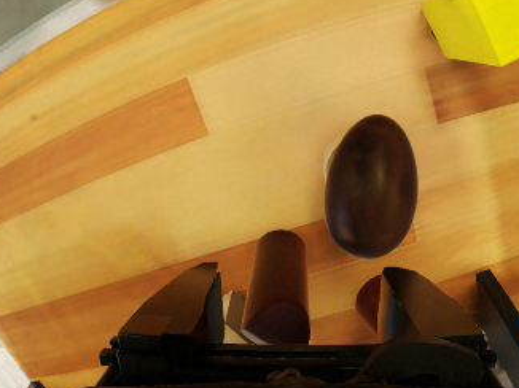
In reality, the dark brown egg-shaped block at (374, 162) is 3.7cm wide.
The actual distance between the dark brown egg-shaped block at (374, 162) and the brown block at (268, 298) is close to 6.6cm.
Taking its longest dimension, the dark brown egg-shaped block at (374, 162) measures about 5.8cm.
